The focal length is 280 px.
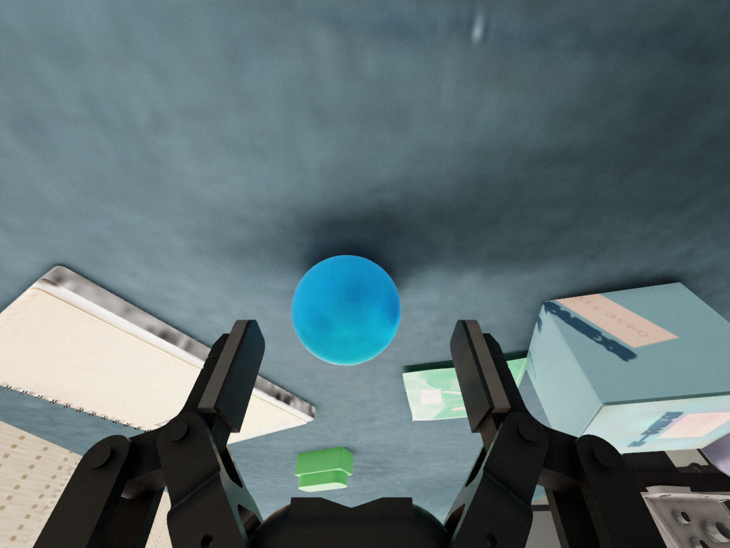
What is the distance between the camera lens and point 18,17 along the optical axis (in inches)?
3.20

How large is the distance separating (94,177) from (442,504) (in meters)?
0.761

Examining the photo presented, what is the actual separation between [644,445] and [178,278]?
271mm

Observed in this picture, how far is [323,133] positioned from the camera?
0.103 metres

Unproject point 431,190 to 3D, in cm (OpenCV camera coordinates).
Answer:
(2.8, -3.6, 11.8)

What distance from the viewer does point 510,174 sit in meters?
0.114

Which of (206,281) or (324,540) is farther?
(206,281)

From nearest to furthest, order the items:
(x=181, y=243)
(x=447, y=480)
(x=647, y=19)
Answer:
(x=647, y=19)
(x=181, y=243)
(x=447, y=480)

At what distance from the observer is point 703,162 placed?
11.1 centimetres

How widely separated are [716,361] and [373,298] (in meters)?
0.153

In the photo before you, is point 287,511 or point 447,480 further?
point 447,480

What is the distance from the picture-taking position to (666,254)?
0.466ft

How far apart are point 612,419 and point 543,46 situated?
0.509 feet

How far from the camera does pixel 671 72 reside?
91 millimetres

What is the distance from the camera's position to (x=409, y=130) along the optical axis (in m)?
0.102

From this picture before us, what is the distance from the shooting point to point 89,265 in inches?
5.67

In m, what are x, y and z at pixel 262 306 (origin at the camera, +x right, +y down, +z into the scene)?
(-0.062, 0.019, 0.166)
